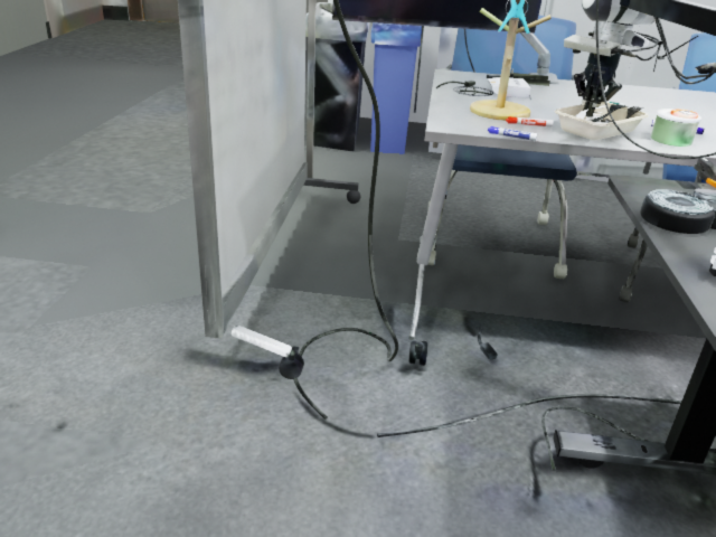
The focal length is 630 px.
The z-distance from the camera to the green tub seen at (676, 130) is 1.55 meters.
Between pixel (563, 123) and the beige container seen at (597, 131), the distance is 0.10 meters.
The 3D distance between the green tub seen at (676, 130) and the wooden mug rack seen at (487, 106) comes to 0.48 meters.
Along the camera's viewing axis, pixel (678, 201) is 1.15 meters out.
